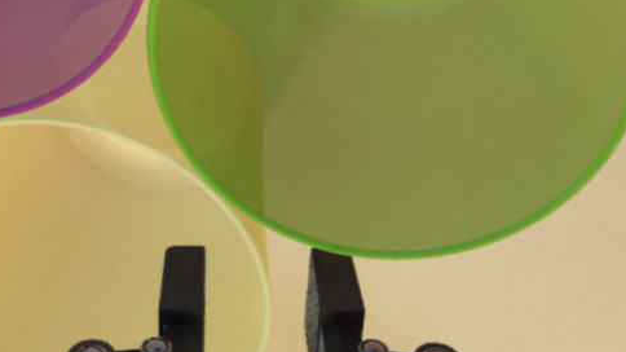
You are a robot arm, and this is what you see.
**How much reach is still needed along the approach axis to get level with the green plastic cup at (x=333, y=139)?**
2.0 centimeters

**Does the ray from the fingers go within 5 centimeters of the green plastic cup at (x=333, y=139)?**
Yep

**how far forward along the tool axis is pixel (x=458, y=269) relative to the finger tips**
6.6 centimeters

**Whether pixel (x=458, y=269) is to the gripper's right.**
Yep

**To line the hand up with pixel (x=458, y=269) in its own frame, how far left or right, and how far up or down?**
Right 5.7 centimeters; down 5.0 centimeters

